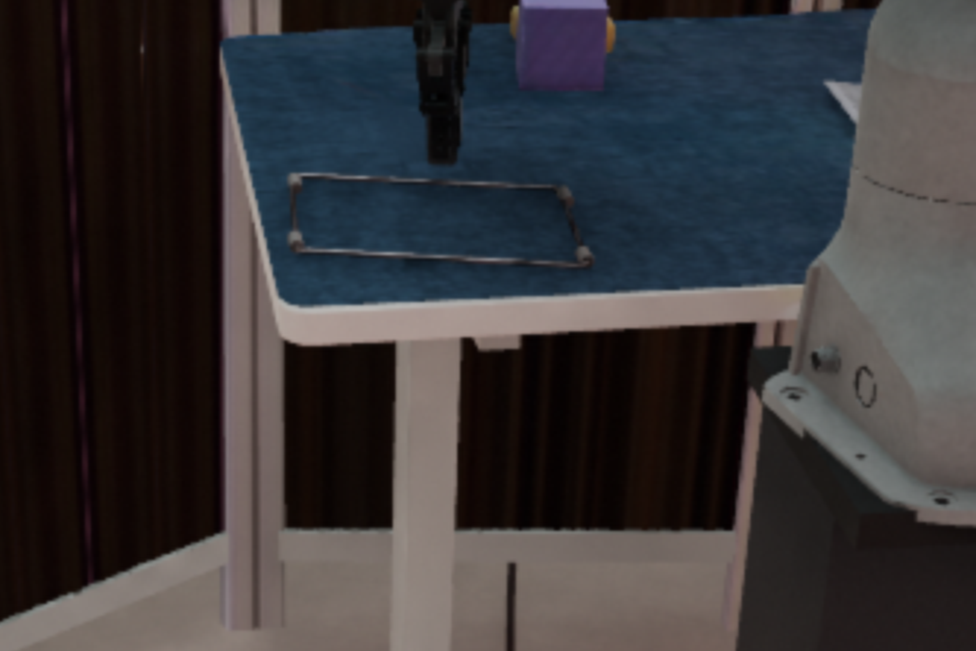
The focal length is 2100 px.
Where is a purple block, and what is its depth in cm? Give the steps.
Pixel: (558, 54)
Edges: (516, 38), (605, 38)
Span in pixels = 605 - 516 = 89 px
Physical span ≈ 7.4 cm
Depth = focal length · physical span / span in pixels = 2100 · 7.4 / 89 = 174.6 cm
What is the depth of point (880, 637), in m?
1.224
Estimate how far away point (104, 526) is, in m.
2.181
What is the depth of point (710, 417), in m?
2.230
